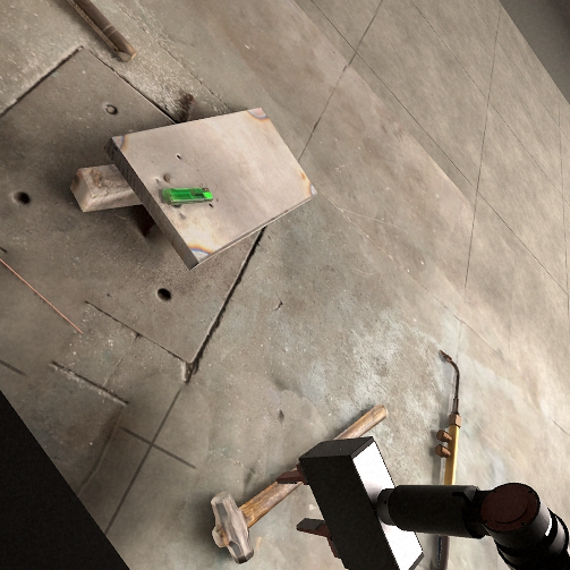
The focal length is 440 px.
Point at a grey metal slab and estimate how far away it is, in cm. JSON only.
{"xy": [221, 151], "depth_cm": 73.1}
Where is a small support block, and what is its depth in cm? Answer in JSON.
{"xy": [94, 192], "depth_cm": 57.7}
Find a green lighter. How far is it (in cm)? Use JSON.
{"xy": [171, 197], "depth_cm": 60.1}
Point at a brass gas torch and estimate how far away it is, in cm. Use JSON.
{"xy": [449, 436], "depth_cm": 91.5}
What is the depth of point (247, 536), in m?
0.579
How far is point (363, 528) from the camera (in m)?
0.472
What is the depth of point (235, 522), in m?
0.574
